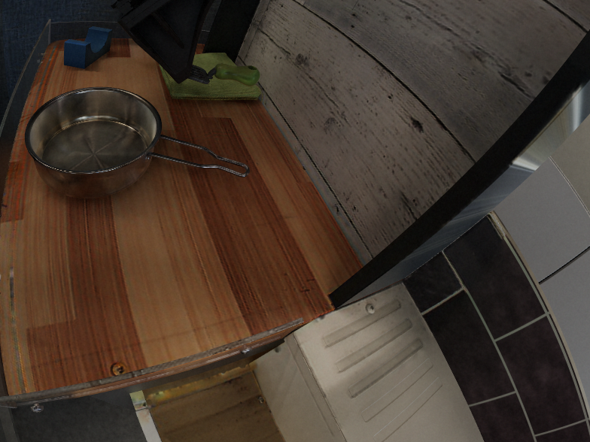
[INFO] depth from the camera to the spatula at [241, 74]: 259 mm
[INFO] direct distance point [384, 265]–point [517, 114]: 115 mm
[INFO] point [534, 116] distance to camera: 86 mm
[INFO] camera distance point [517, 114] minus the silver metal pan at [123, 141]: -75 mm
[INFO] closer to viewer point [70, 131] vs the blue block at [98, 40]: point [70, 131]
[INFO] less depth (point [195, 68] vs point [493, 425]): point [493, 425]
